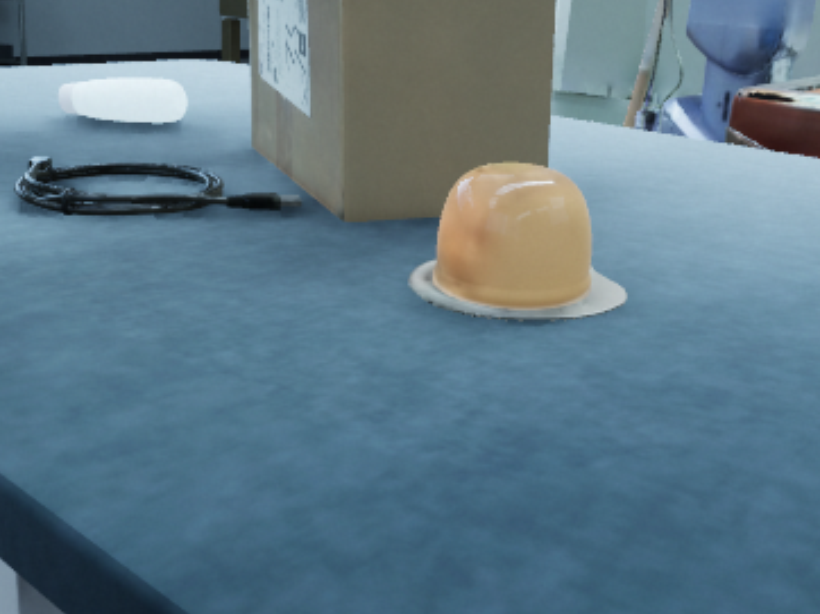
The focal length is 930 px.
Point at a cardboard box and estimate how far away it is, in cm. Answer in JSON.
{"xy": [433, 89], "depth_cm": 52.7}
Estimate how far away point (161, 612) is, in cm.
20.8
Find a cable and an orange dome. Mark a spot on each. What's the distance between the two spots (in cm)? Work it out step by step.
Cable: pixel (46, 200), depth: about 50.5 cm
Orange dome: pixel (519, 273), depth: about 39.6 cm
Difference in the image plane: about 25.6 cm
Depth difference = 50.5 - 39.6 = 10.9 cm
Total distance = sqrt(difference in the image plane^2 + depth difference^2) = sqrt(25.6^2 + 10.9^2) = 27.8 cm
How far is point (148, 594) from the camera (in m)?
0.212
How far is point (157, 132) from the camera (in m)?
0.752
